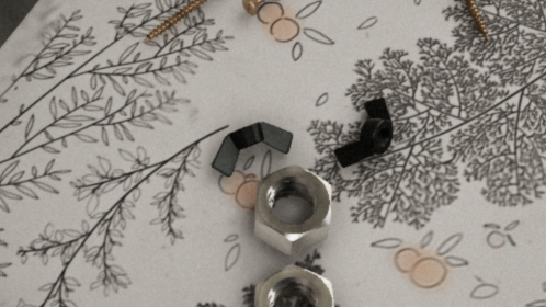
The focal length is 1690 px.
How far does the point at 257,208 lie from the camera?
51.2 centimetres

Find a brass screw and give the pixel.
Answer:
(250, 3)

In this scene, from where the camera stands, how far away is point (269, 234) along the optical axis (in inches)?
20.21

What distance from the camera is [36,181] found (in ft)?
1.730

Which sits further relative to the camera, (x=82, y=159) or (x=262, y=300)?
(x=82, y=159)

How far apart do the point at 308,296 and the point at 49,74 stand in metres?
0.114

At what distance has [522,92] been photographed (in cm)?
54.9

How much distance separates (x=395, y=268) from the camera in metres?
0.519

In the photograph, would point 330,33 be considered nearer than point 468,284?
No

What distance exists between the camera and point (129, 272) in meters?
0.514

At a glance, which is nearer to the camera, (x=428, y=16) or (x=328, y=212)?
(x=328, y=212)

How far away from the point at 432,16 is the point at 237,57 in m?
0.067

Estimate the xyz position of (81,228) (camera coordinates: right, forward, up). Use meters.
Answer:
(-0.059, 0.521, -0.023)

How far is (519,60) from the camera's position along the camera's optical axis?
555 millimetres

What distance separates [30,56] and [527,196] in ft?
0.544

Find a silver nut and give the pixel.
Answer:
[266,290]

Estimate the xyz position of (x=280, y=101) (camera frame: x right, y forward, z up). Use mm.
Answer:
(2, 544, 17)

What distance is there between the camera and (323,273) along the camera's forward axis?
1.696 feet

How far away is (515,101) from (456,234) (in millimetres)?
52
